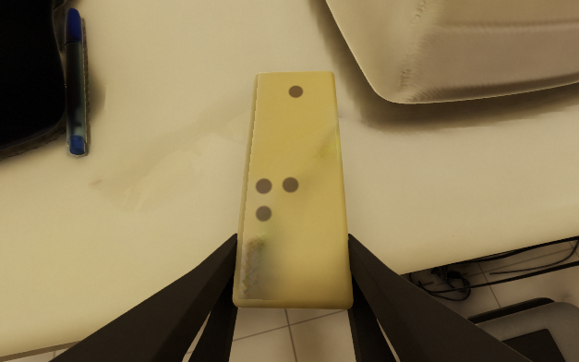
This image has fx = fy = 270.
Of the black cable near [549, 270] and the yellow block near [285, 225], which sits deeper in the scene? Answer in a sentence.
The black cable lies farther out.
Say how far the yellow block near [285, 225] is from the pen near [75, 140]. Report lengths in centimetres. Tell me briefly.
Estimated: 16.6 cm.
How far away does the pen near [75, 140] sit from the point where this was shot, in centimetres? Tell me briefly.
Close to 18.2 cm.
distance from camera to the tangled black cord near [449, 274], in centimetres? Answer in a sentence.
Its depth is about 90.4 cm.
